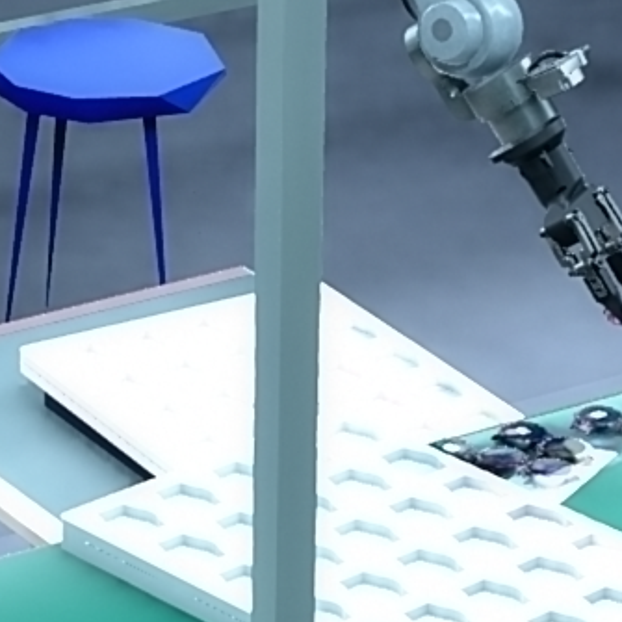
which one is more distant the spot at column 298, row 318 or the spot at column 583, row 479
The spot at column 583, row 479
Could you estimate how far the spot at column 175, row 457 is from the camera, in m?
Roughly 4.14 m
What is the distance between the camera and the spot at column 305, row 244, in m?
Roughly 2.86 m
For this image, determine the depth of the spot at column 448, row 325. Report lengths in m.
Roughly 6.10 m
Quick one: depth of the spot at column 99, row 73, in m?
Roughly 5.70 m
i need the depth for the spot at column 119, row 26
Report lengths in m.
Roughly 5.86 m
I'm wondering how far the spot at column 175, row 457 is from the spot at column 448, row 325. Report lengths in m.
Roughly 2.00 m
